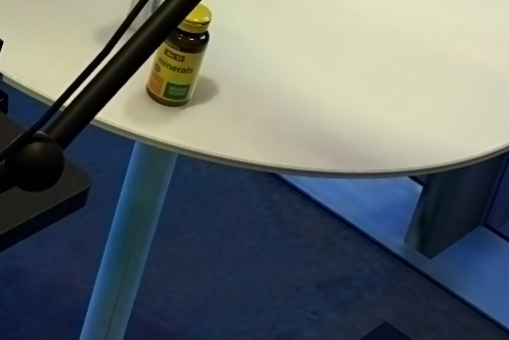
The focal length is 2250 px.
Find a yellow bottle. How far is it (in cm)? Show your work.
Location: (184, 64)
Opposite edges: (153, 57), (199, 72)
Size in the image = sqrt((199 - 153)^2 + (72 - 57)^2) = 48 px
True size: about 5.0 cm
Distance = focal length * true size / size in the image = 2250 * 5.0 / 48 = 234.4 cm
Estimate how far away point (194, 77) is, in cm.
233.2
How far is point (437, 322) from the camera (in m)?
3.881
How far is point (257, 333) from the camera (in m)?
3.753
